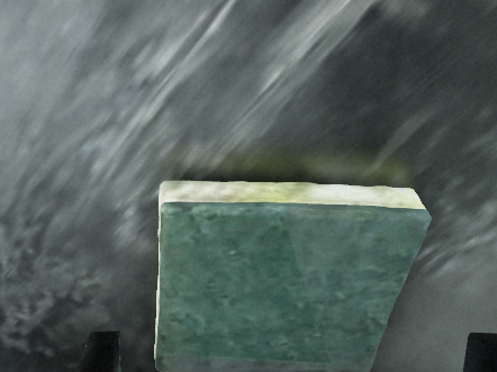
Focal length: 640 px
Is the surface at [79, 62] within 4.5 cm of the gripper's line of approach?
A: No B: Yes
A

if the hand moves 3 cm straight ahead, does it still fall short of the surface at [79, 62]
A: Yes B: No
B

